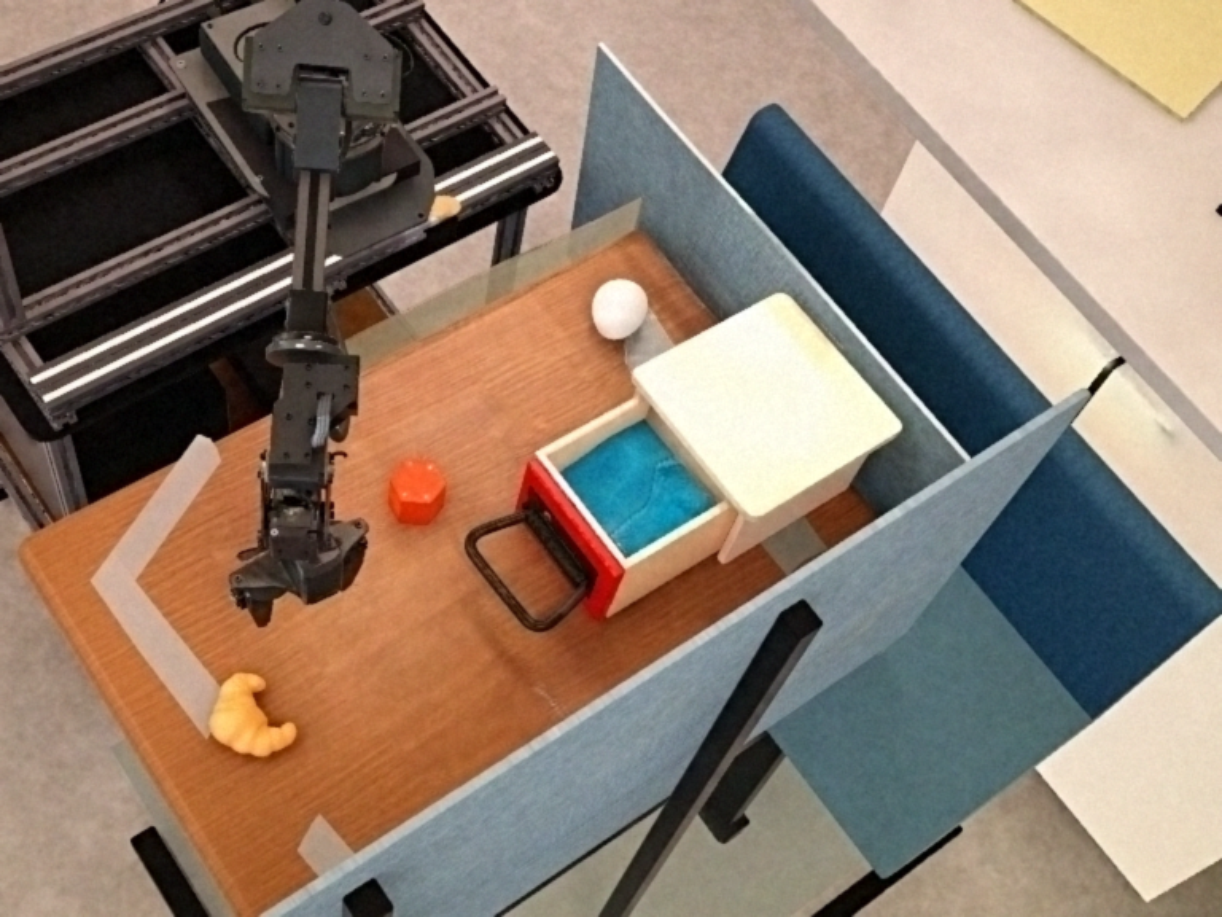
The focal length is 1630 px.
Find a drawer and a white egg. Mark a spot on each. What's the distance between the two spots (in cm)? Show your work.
Drawer: pixel (673, 551), depth ≈ 123.8 cm
White egg: pixel (626, 296), depth ≈ 137.5 cm
Difference across the image ≈ 21.0 cm
Depth difference = 137.5 - 123.8 = 13.7 cm
Straight-line distance = sqrt(difference across the image^2 + depth difference^2) = sqrt(21.0^2 + 13.7^2) = 25.1 cm
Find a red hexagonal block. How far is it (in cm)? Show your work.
Position in the image: (416, 481)
Edges: (417, 458), (417, 524)
Size in pixels = 524 - 458 = 66 px
Actual size ≈ 5.3 cm
Depth = focal length * actual size / size in pixels = 1630 * 5.3 / 66 = 130.9 cm
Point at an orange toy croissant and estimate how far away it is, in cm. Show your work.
Position in the image: (247, 736)
Edges: (223, 684), (270, 754)
Size in pixels = sqrt((270 - 223)^2 + (754 - 684)^2) = 84 px
Actual size ≈ 6.2 cm
Depth = focal length * actual size / size in pixels = 1630 * 6.2 / 84 = 120.3 cm
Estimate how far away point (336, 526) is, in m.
1.123
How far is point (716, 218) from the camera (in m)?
1.377
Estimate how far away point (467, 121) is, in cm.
151.5
